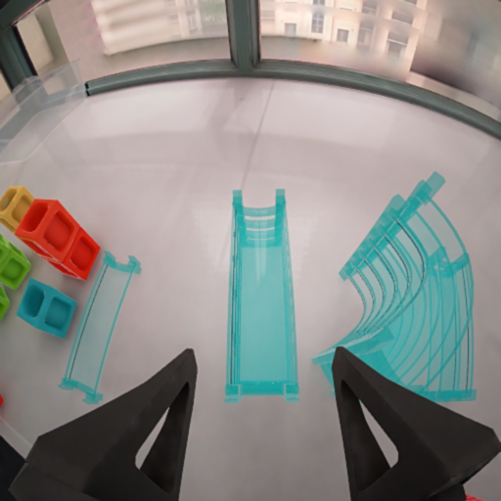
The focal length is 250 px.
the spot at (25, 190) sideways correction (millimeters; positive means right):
-272
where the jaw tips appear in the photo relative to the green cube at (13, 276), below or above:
below
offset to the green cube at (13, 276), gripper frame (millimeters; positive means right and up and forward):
[-322, -33, 111]
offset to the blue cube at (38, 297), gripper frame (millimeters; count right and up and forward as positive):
[-234, -37, 81]
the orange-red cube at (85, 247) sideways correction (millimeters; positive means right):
-191
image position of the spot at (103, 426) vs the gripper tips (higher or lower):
lower
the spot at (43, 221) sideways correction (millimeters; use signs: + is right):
-191
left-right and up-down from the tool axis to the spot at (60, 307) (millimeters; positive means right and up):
[-203, -46]
